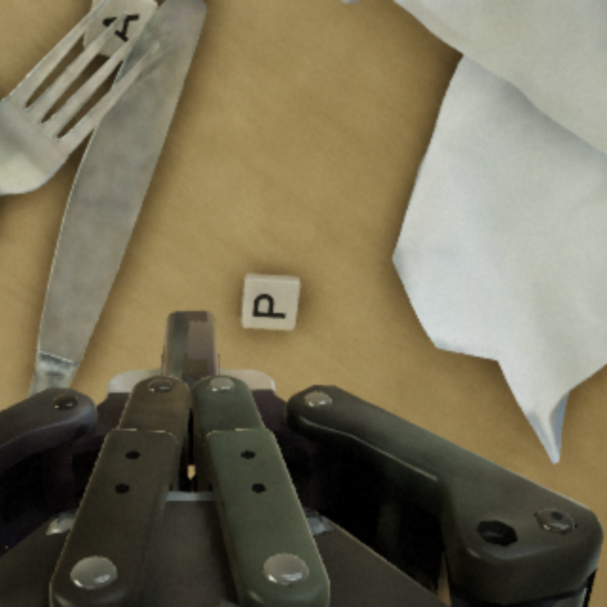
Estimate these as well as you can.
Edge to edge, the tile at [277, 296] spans 1.9 cm.
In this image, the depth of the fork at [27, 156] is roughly 26.0 cm.
